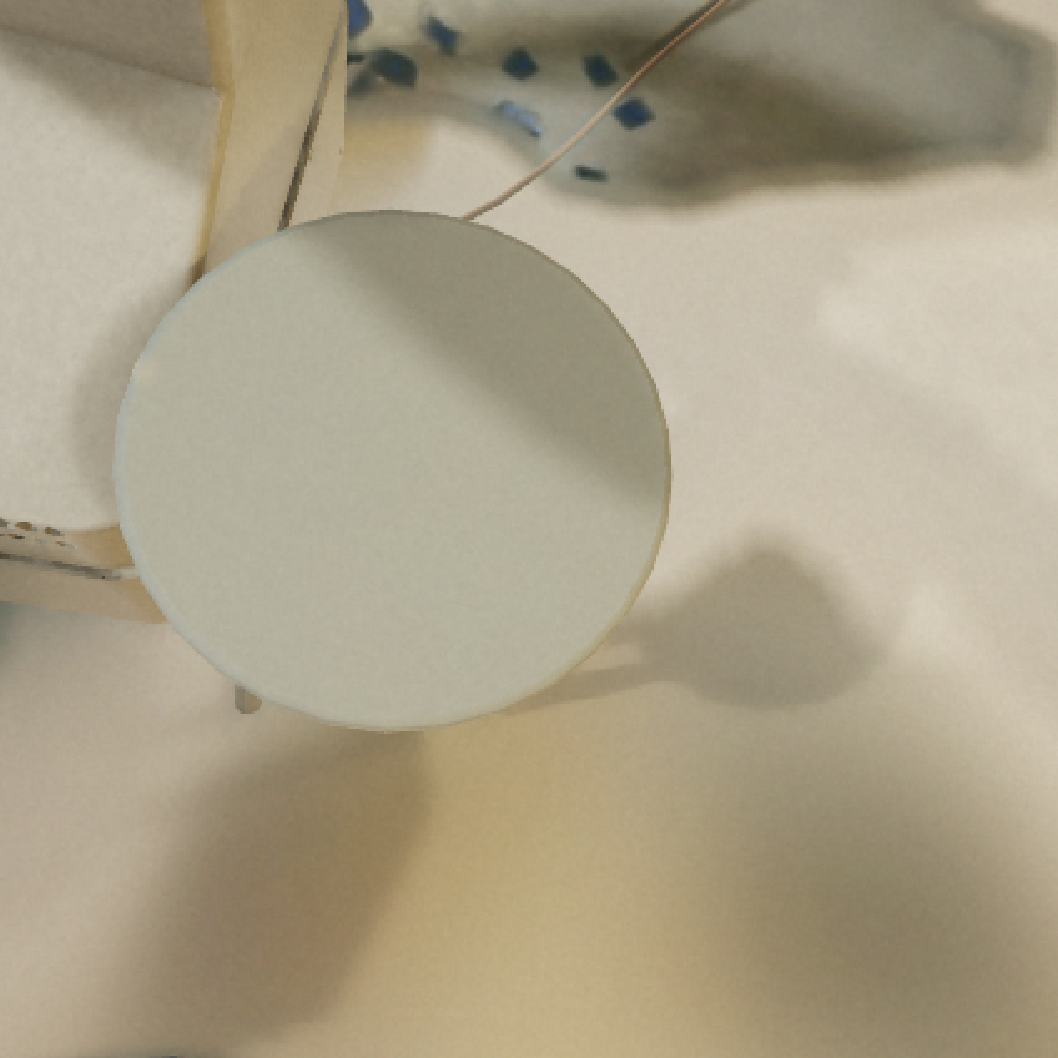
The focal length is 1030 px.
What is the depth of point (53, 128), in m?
0.489
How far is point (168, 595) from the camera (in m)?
0.453
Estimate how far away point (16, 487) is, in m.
0.526
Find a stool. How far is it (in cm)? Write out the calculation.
Location: (462, 462)
Endpoints: (150, 591), (638, 346)
Span in pixels = √((638 − 150)² + (591 − 346)²) = 546 px
Actual span ≈ 26.5 cm
Depth = focal length × actual span ÷ span in pixels = 1030 × 26.5 ÷ 546 = 50.0 cm
